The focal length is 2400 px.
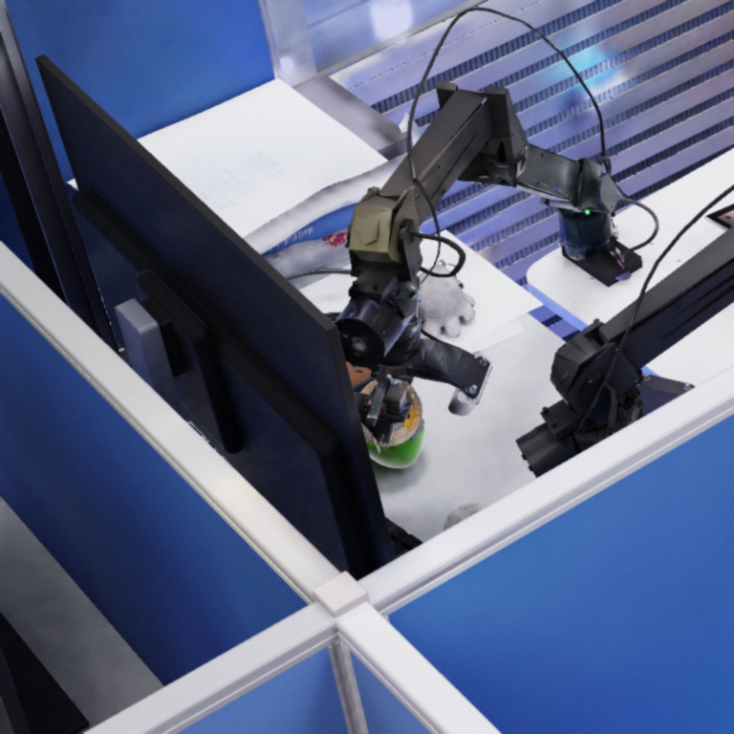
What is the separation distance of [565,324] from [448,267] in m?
0.789

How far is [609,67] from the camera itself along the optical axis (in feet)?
11.509

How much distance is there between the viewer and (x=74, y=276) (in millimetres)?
2679

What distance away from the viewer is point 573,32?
3.422 metres

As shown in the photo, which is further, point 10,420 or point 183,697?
point 10,420

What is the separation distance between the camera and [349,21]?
10.538 feet

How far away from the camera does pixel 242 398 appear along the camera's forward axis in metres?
2.313

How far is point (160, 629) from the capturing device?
236.4cm

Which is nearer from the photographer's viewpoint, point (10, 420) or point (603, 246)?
point (10, 420)

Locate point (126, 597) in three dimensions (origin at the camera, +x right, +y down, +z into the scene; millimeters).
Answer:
(-243, 234, 2427)

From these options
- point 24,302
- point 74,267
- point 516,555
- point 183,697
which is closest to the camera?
point 183,697

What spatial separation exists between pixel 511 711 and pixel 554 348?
33.13 inches

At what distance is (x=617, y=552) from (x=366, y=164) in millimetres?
1060

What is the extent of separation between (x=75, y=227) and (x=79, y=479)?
0.377 metres

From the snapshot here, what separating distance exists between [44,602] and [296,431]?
1.683ft

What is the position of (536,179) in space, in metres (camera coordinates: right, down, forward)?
(0.188, -0.208, 2.657)

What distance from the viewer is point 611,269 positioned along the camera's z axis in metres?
2.852

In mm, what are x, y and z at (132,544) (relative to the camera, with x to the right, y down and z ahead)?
(-225, 170, 2299)

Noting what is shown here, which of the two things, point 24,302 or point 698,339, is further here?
point 698,339

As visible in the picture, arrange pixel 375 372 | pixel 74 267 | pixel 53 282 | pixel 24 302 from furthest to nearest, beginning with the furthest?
1. pixel 53 282
2. pixel 74 267
3. pixel 375 372
4. pixel 24 302

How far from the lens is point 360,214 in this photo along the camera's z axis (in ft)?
7.754

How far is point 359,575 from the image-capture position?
2.263m

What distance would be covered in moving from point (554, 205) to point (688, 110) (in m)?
0.883
